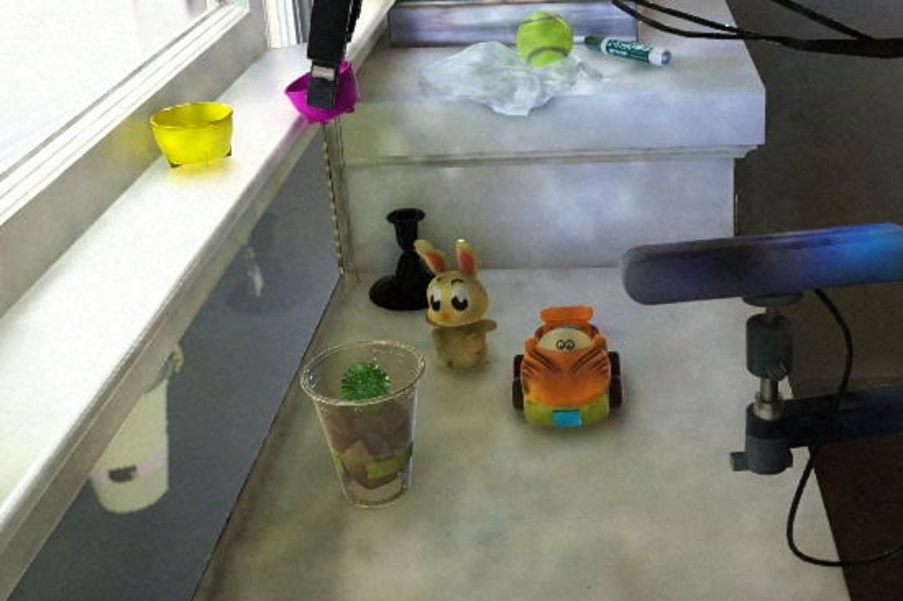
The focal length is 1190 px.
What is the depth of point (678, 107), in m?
1.24
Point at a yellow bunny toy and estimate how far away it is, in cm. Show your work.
Position in the image: (465, 325)
Edge pixels: (442, 253), (473, 367)
Size in the image = sqrt((473 - 442)**2 + (367 - 253)**2) = 118 px
Actual size ~ 11.4 cm
Distance from the camera = focal length * actual size / size in the image = 1190 * 11.4 / 118 = 115.0 cm
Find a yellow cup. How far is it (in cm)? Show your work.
Position in the image: (184, 135)
Edge pixels: (154, 137), (232, 133)
Size in the image = sqrt((232 - 154)**2 + (137 - 133)**2) = 78 px
Actual size ~ 5.4 cm
Distance from the camera = focal length * actual size / size in the image = 1190 * 5.4 / 78 = 82.4 cm
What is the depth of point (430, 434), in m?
1.04
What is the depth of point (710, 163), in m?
1.28
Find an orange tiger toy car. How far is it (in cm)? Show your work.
Position in the image: (549, 378)
Edge pixels: (512, 370), (620, 362)
Size in the image = sqrt((620 - 512)**2 + (370 - 362)**2) = 108 px
Actual size ~ 10.0 cm
Distance from the camera = focal length * actual size / size in the image = 1190 * 10.0 / 108 = 110.2 cm
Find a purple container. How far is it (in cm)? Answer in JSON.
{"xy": [299, 86], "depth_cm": 98.5}
